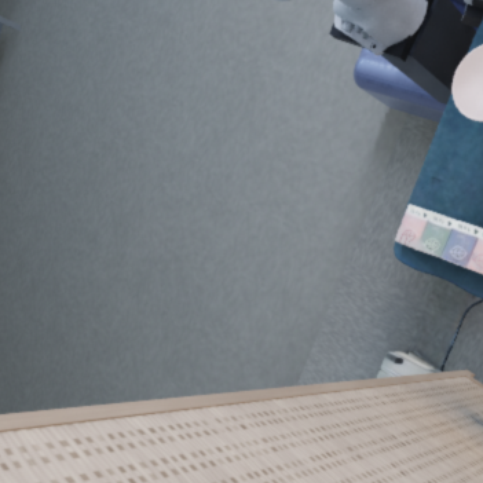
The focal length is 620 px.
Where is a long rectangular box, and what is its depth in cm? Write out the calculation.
Pixel: (474, 253)
Opposite edges: (459, 265), (473, 224)
Span in the image = √((473 − 459)² + (265 − 224)²) = 43 px
Actual span ≈ 8.0 cm
Distance = focal length × actual span ÷ span in the image = 620 × 8.0 ÷ 43 = 115.3 cm
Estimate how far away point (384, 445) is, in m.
1.176
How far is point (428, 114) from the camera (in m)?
1.925
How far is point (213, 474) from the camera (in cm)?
83.5
